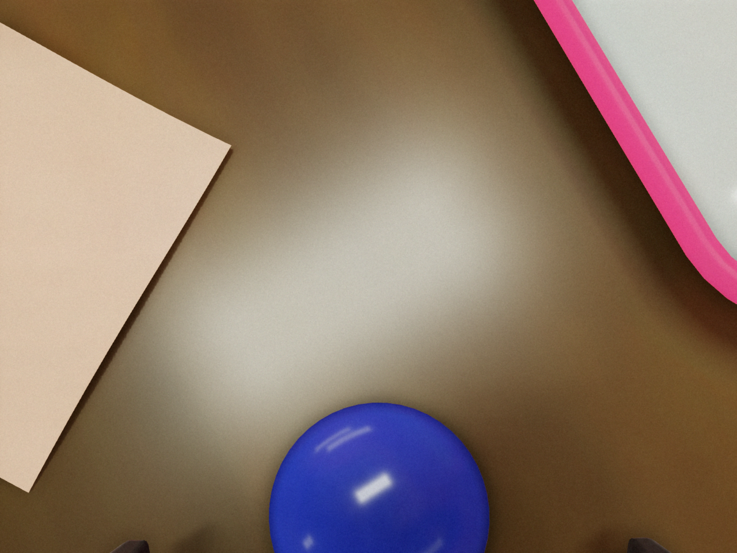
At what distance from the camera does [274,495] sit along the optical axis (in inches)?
5.04

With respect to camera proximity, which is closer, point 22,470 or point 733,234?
point 733,234

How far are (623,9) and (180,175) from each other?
85mm

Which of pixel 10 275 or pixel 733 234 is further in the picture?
pixel 10 275

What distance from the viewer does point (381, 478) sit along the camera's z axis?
0.123m

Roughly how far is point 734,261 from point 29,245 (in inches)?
4.90

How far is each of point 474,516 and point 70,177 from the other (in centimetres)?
9.9

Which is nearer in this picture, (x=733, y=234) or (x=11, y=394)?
(x=733, y=234)

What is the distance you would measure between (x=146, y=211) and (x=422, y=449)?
0.226ft

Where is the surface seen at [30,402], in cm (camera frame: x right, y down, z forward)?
(-6.3, 2.3, 13.2)

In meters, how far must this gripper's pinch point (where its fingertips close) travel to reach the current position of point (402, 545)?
0.015

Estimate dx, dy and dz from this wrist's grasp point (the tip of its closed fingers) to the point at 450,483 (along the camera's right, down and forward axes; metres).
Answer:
(0.012, -0.008, 0.018)

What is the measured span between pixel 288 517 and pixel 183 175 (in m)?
0.067

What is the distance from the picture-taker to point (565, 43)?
119 millimetres

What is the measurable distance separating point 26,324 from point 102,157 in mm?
35

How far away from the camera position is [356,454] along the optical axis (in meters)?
0.125

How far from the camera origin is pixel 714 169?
4.38 inches

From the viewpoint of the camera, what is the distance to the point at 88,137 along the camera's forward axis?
0.141m

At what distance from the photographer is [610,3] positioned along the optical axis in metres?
0.115

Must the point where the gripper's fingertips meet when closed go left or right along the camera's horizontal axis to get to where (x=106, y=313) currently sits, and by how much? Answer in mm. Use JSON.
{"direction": "left", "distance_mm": 52}

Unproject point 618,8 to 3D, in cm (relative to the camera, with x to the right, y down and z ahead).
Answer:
(4.0, -4.3, 11.5)

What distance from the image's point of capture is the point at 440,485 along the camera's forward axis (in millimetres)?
124

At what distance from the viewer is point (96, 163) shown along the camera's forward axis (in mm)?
140

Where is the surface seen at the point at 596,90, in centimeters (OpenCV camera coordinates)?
(3.7, -3.1, 11.7)
